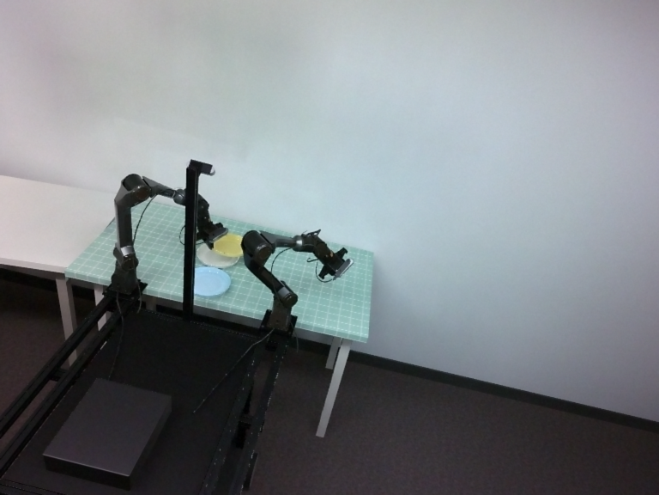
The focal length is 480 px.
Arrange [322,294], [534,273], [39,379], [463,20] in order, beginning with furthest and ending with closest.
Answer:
[534,273], [322,294], [463,20], [39,379]

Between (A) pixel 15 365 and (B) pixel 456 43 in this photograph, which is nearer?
(B) pixel 456 43

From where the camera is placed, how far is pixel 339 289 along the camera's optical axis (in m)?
2.07

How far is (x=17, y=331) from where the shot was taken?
2497mm

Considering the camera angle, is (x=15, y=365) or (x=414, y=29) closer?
(x=414, y=29)

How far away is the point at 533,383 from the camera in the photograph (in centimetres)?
269.1

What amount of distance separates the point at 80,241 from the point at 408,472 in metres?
1.79

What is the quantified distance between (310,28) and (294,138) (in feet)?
1.48

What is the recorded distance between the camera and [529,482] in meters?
2.33

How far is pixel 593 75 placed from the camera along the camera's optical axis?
5.958ft

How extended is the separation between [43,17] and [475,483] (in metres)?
2.79

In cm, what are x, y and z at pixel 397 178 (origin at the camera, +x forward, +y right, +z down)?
(214.1, 30.5, -30.8)

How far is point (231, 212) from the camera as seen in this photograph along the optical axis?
234.9 cm

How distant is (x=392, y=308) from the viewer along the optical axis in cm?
253.5

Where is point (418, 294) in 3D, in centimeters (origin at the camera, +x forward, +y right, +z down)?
(246.6, 45.7, 24.0)

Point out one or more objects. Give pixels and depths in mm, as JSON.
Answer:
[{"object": "blue plate", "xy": [216, 286], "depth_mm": 1932}]

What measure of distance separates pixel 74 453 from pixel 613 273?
2277mm

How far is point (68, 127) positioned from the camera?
2.22 metres
